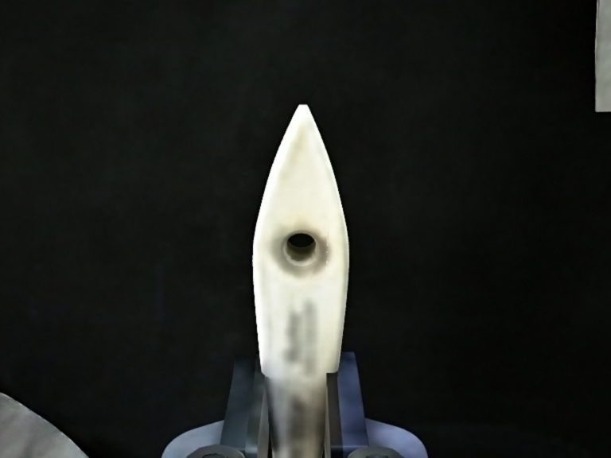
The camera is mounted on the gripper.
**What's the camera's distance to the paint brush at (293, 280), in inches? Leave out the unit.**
5.2

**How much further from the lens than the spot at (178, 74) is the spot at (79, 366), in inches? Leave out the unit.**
1.2

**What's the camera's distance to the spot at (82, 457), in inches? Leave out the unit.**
8.1

